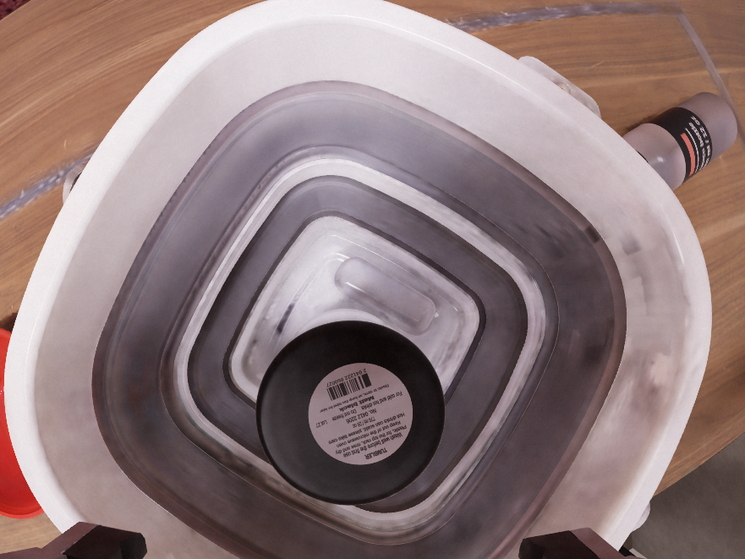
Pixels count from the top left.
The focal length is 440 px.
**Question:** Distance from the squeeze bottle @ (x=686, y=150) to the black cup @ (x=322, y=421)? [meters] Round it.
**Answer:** I'd say 0.36 metres.

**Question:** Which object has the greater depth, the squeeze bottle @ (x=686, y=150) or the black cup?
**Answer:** The more distant is the squeeze bottle.

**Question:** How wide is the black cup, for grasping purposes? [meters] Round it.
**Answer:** 0.07 metres, roughly.

